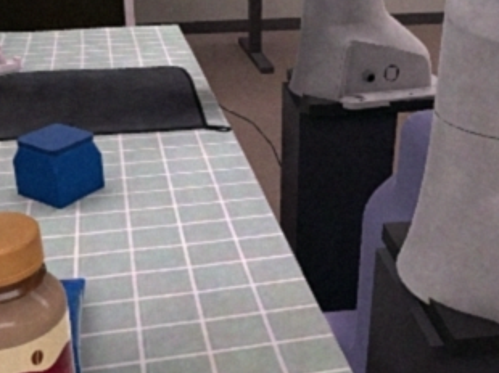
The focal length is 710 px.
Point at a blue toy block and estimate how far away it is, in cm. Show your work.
Location: (39, 158)
Opposite edges: (16, 182), (98, 149)
Apparent size = √((98 - 16)² + (182 - 149)²) = 88 px
Real size ≈ 8.8 cm
Depth = focal length · real size / apparent size = 710 · 8.8 / 88 = 71.0 cm
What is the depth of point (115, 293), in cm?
56.6
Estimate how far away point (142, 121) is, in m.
0.911
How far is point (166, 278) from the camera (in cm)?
58.6
